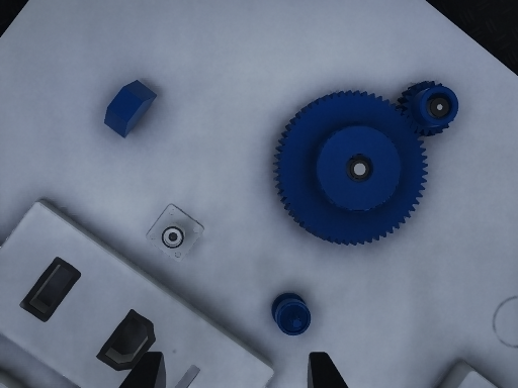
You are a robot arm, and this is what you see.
Euclidean distance to the blue cylinder from fingertips = 10 centimetres
jaw tips to the blue block forward along the gripper's axis = 10 centimetres
forward gap from the gripper tips along the approach axis to point [144, 37] = 14 centimetres
measured fingertip distance to point [423, 154] = 14 centimetres
the blue block left-right relation to gripper = left
point [104, 50] left-right offset from the fingertips = left: 6 centimetres
